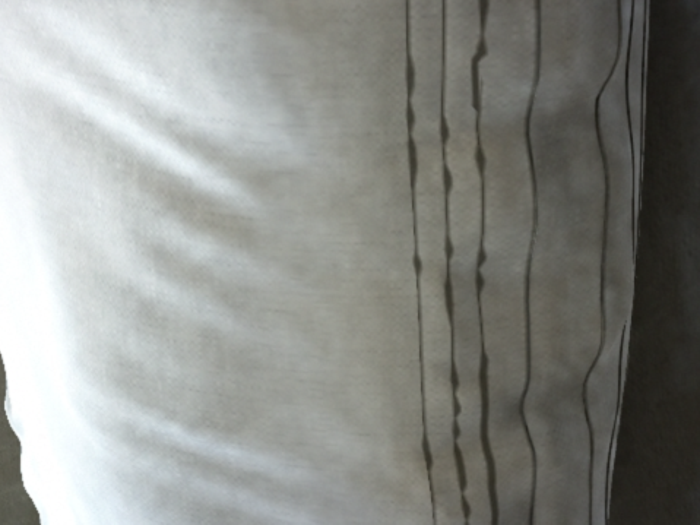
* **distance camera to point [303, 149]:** 139 millimetres
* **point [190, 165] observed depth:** 147 millimetres
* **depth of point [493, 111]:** 136 millimetres
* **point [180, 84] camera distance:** 140 millimetres
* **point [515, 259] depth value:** 146 millimetres
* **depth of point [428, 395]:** 153 millimetres
